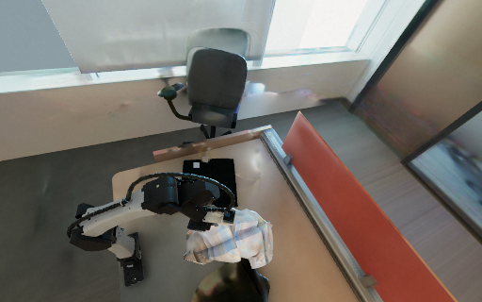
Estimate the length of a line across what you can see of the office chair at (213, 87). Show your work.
Actual size ≈ 66.9 cm
Edges: (188, 120), (239, 54)
Size in the image = √((239 - 188)² + (120 - 54)²) = 83 px
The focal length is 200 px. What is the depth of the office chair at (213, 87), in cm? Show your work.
Depth = focal length × actual size / size in the image = 200 × 66.9 / 83 = 161.2 cm
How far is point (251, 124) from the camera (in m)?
2.545
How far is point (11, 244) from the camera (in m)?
1.451
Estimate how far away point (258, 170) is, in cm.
124.1
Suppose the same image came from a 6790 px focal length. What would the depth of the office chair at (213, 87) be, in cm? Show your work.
Depth = focal length × actual size / size in the image = 6790 × 66.9 / 83 = 5472.9 cm
